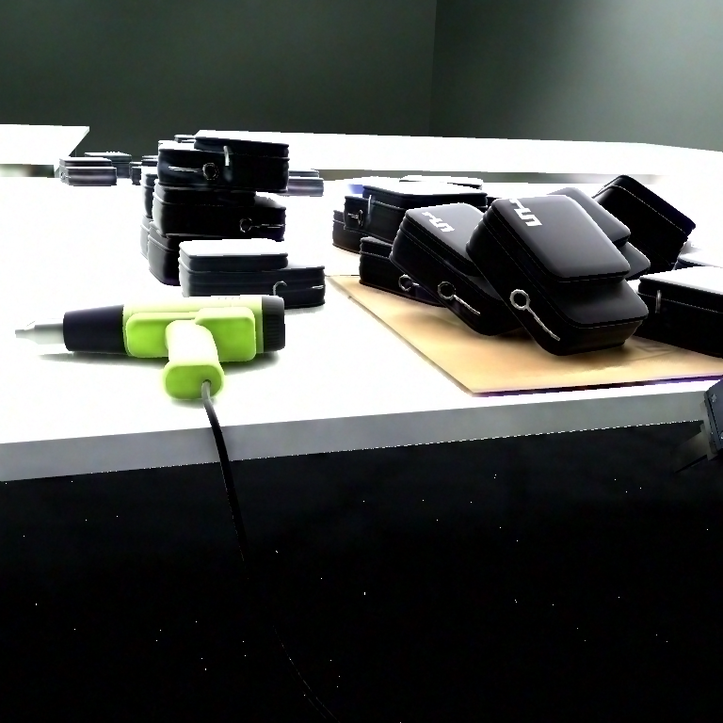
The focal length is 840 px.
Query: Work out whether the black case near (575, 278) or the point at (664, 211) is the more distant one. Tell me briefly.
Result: The more distant is the point at (664, 211).
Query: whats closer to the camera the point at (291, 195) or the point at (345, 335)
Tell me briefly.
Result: The point at (345, 335), by the look of it.
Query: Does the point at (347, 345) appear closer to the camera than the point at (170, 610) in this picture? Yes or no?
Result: yes
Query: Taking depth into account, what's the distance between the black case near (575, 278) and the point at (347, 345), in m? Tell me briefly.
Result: Somewhere around 0.25 meters.
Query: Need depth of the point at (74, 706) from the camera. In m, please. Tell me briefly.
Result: Roughly 1.41 meters from the viewpoint.
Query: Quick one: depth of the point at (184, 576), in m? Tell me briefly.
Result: 1.80 meters, roughly.
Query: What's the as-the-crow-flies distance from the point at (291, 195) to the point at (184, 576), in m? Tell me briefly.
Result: The distance is about 1.03 meters.
